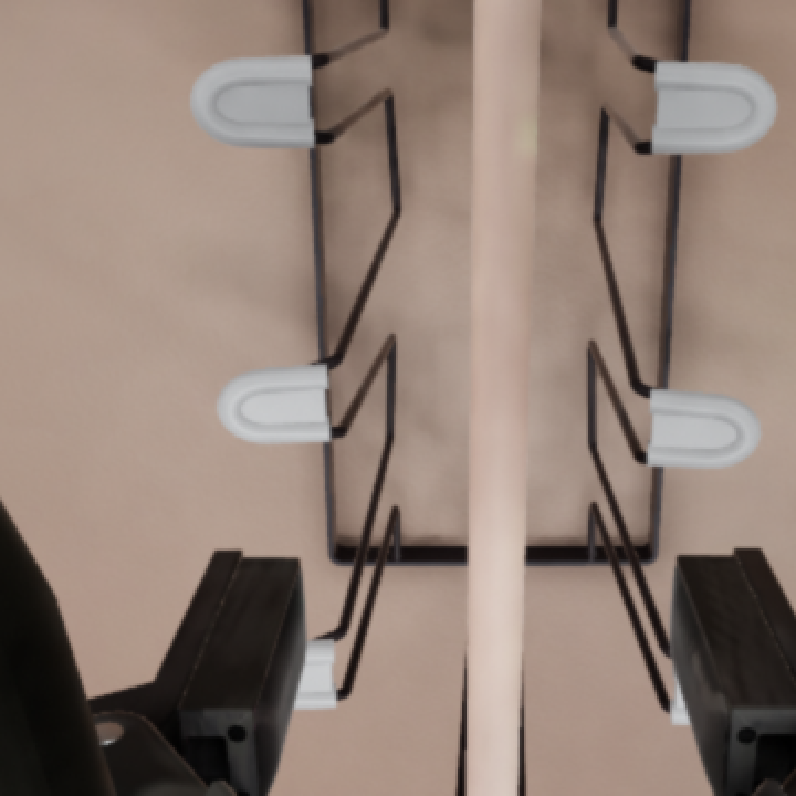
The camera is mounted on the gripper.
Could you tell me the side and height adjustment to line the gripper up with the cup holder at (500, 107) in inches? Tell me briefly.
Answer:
Needs 0.1 inches right and 3.1 inches up to point at the cup holder at (500, 107).
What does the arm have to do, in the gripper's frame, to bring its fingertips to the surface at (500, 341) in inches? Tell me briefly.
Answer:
Looks like 0.1 inches right, 1.2 inches up and 1.9 inches forward.
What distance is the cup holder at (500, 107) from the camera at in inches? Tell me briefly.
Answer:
Maybe 9.1 inches.
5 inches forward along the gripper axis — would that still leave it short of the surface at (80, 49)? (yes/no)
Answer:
Yes
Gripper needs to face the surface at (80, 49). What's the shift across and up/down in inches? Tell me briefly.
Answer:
Adjust 5.5 inches left and 3.3 inches up.
